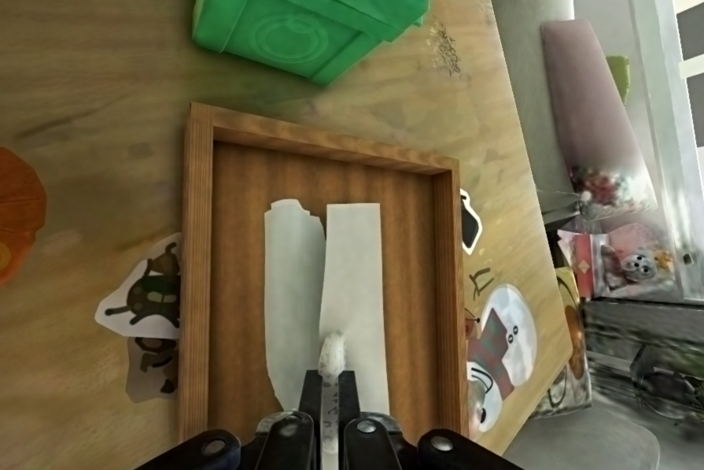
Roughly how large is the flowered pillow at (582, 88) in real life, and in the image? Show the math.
Physical size ~ 69.8 cm
Endpoints: (562, 20), (621, 215)
Size in the image = sqrt((621 - 562)**2 + (215 - 20)**2) = 204 px
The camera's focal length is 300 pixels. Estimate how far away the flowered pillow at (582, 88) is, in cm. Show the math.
Depth = focal length * physical size / size in the image = 300 * 69.8 / 204 = 102.6 cm
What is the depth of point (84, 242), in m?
0.115
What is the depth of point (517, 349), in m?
0.265
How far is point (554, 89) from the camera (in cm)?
106.1
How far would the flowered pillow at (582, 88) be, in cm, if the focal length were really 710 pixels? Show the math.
Depth = focal length * physical size / size in the image = 710 * 69.8 / 204 = 242.9 cm
